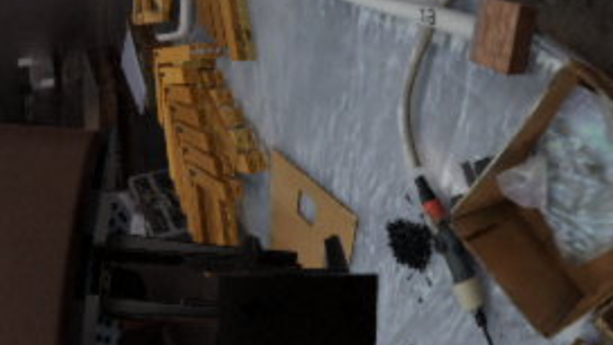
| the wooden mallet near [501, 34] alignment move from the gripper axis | right 254mm / up 97mm |
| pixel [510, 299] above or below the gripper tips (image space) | below |
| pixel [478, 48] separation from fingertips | 425mm |
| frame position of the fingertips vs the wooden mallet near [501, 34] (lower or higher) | lower |
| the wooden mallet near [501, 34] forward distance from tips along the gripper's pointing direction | 315mm |
